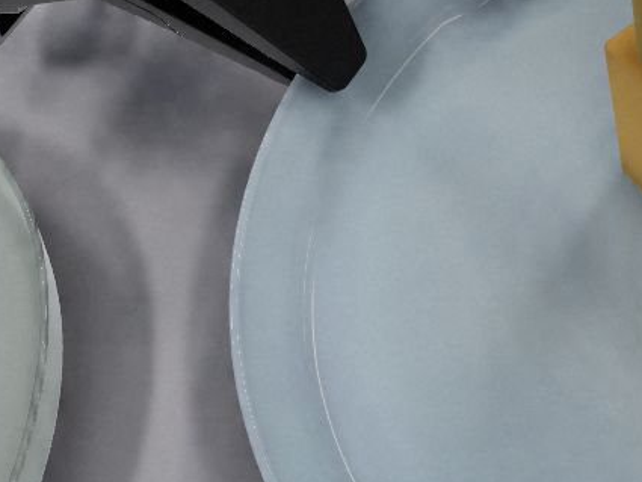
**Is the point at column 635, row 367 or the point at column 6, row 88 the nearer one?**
The point at column 635, row 367

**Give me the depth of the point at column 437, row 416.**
Approximately 0.160 meters

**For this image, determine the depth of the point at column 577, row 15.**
Approximately 0.191 meters

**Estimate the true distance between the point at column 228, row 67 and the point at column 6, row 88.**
Approximately 0.074 meters

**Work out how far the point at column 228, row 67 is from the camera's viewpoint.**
Approximately 0.239 meters

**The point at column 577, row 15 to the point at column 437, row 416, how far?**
Approximately 0.093 meters

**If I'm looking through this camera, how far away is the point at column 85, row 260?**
Approximately 0.225 meters

